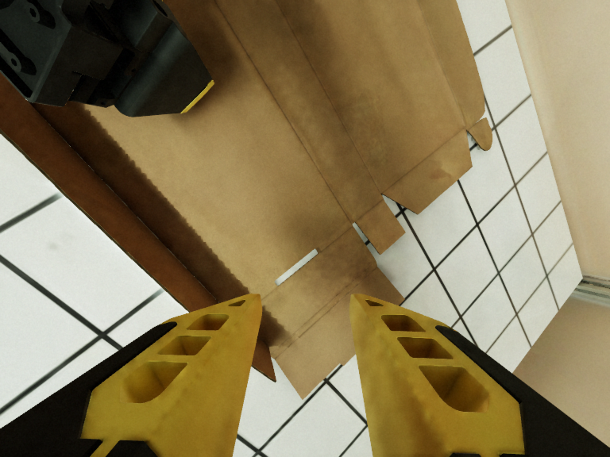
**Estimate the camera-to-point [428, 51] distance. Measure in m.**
roughly 0.219 m

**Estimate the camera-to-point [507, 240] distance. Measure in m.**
roughly 0.298 m

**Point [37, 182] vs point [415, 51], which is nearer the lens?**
point [37, 182]

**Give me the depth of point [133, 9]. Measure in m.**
roughly 0.081 m

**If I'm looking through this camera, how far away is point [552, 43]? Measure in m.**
roughly 0.269 m

